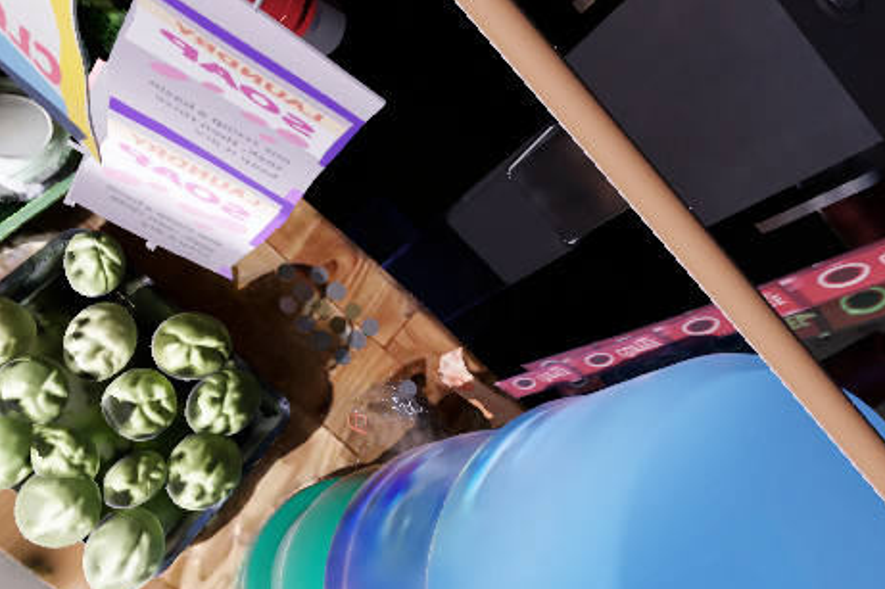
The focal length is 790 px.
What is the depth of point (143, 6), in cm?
35.0
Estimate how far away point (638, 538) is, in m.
0.343
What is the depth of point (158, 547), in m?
0.812
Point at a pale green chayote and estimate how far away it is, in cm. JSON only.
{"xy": [204, 471], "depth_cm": 83.7}
